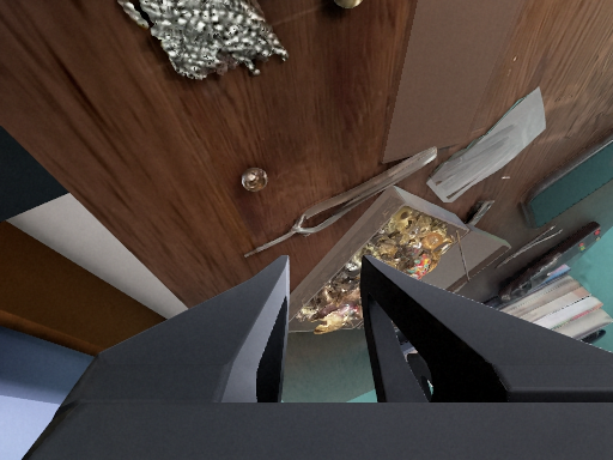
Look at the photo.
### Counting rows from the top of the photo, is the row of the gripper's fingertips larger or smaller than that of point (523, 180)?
larger

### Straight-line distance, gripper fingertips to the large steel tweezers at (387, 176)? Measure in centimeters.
9cm

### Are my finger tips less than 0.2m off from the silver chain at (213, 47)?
yep

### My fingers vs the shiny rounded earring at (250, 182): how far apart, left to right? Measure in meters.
0.03m left

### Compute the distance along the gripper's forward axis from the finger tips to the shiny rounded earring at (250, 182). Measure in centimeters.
4cm

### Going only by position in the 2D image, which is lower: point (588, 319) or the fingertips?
point (588, 319)

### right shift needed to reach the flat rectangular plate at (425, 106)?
yep

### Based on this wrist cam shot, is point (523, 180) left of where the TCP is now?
nope

